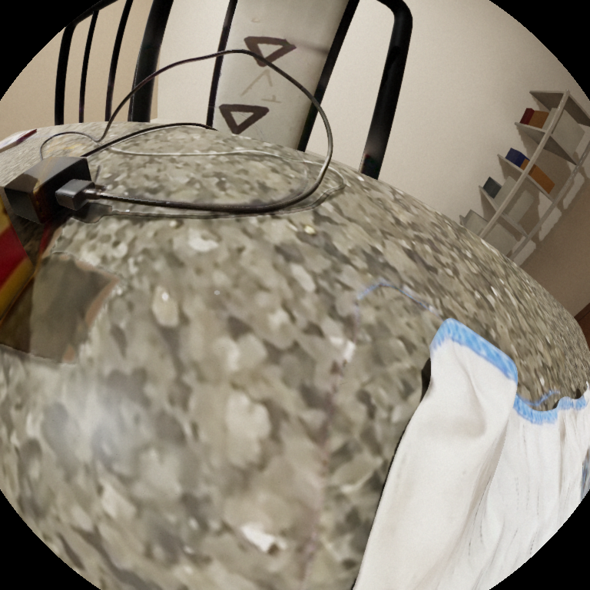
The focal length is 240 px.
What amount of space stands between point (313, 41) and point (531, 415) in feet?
1.262

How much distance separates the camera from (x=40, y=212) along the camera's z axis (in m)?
0.068

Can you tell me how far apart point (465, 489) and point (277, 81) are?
0.360 meters

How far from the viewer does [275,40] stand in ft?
0.568

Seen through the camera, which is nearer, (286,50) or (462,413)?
(462,413)

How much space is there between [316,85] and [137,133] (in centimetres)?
21.8

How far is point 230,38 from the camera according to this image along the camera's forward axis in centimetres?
17.1

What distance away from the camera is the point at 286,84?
21.7cm

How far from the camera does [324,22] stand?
156 millimetres

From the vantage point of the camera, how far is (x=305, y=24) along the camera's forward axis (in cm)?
15.7

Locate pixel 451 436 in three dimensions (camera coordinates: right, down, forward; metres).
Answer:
(0.037, 0.034, 0.043)

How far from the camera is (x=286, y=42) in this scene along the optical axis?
0.176 metres

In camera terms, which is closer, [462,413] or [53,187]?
[462,413]

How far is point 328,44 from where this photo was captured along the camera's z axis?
0.592ft

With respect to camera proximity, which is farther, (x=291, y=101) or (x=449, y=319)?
(x=291, y=101)

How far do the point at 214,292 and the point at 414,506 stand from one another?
0.271ft

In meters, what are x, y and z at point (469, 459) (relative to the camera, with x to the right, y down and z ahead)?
(0.041, 0.039, 0.038)
